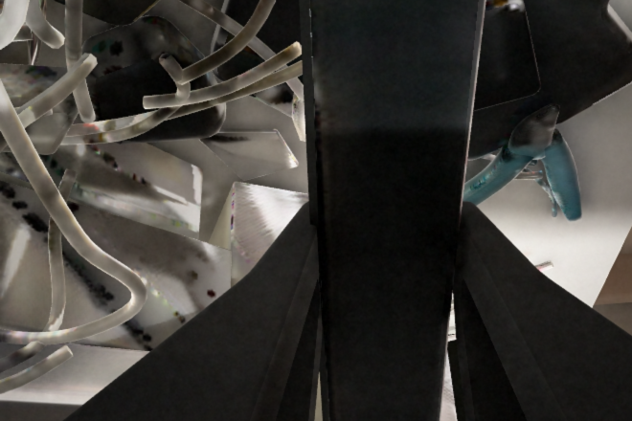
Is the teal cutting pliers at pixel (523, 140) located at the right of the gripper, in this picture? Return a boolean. True
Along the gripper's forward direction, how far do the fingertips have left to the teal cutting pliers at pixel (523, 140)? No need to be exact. ~11 centimeters
